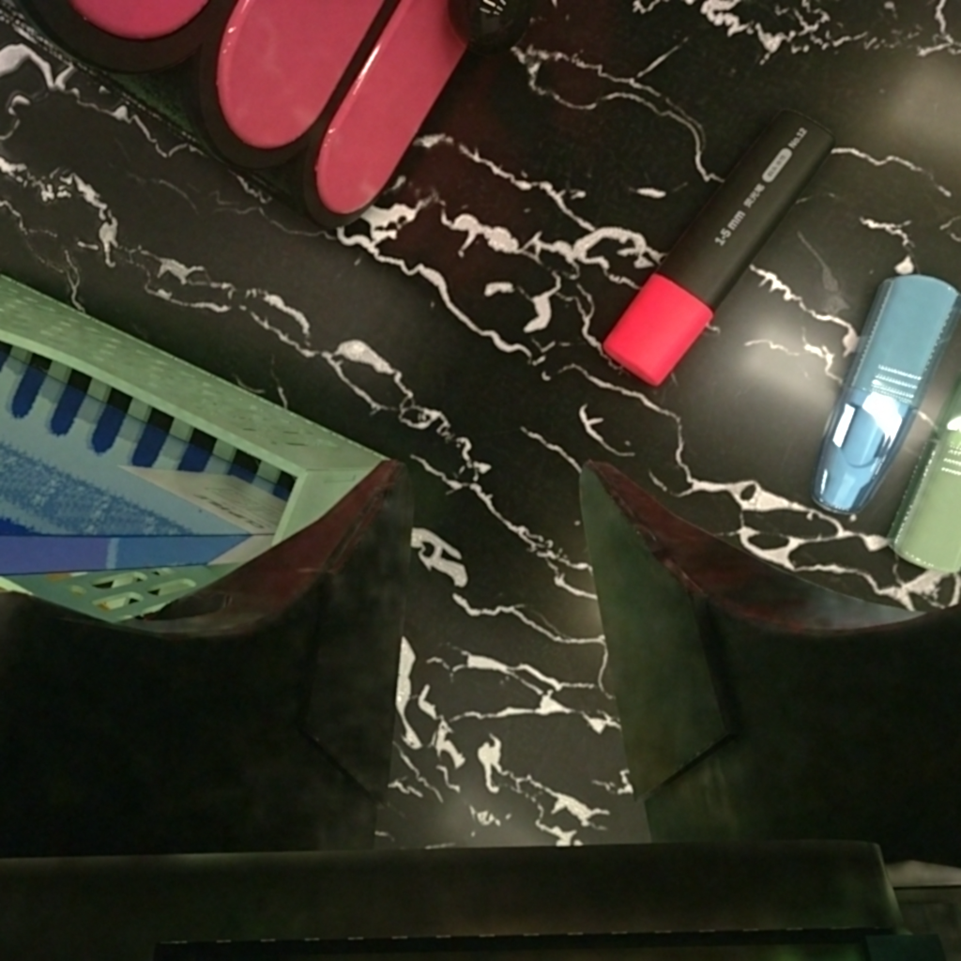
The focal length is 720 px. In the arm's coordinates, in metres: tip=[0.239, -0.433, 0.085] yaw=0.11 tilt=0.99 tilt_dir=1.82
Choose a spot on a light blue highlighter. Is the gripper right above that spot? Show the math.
Light blue highlighter: pixel (925, 306)
Going straight down, the gripper lands at: (571, 456)
Offset right in the picture ≈ 0.124 m
Offset up in the picture ≈ 0.047 m
Picture right, in the arm's axes = (cos(yaw), sin(yaw)) = (cos(0.11), sin(0.11)) = (0.994, 0.110)
Picture up, in the arm's axes = (-sin(yaw), cos(yaw)) = (-0.110, 0.994)
Move = offset right × picture right + offset up × picture up = 0.124 × (0.994, 0.110) + 0.047 × (-0.110, 0.994) = (0.118, 0.060) m
New position = tip + move = (0.239, -0.433) + (0.118, 0.060) = (0.357, -0.373) m
Distance to move = √(0.118² + 0.060²) = 0.132 m
Lined up (within 0.02 m)? 0.132 ≥ 0.02, so no
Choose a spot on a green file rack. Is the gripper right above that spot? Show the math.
Green file rack: pixel (22, 321)
Going straight down, the gripper lands at: (571, 456)
Offset right in the picture ≈ -0.193 m
Offset up in the picture ≈ 0.059 m
Picture right, in the arm's axes = (cos(yaw), sin(yaw)) = (cos(0.11), sin(0.11)) = (0.994, 0.110)
Picture up, in the arm's axes = (-sin(yaw), cos(yaw)) = (-0.110, 0.994)
Move = offset right × picture right + offset up × picture up = -0.193 × (0.994, 0.110) + 0.059 × (-0.110, 0.994) = (-0.198, 0.037) m
New position = tip + move = (0.239, -0.433) + (-0.198, 0.037) = (0.041, -0.396) m
Distance to move = √((-0.198)² + 0.037²) = 0.201 m
Lined up (within 0.02 m)? 0.201 ≥ 0.02, so no
